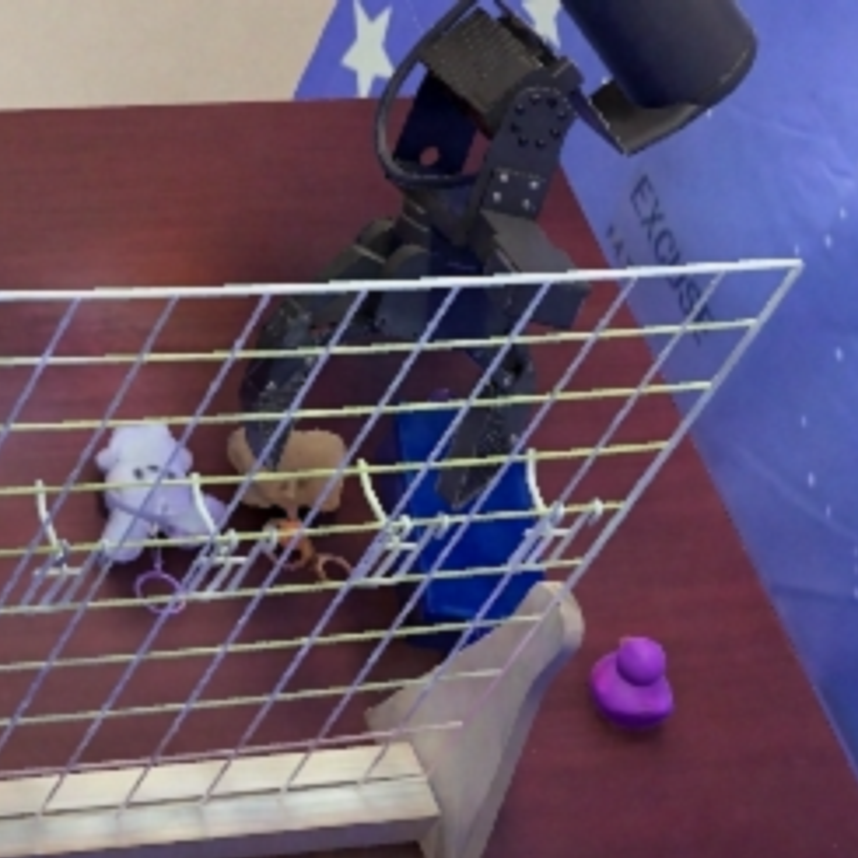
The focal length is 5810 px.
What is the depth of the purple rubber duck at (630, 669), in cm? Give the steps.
Real size ≈ 5.0 cm
Opposite edges: (630, 637), (630, 727)
Apparent size = 727 − 637 = 90 px
Distance from the camera = focal length × real size ÷ apparent size = 5810 × 5.0 ÷ 90 = 322.8 cm
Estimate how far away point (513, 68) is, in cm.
297.1
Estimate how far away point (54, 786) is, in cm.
298.4
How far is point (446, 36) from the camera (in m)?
3.028
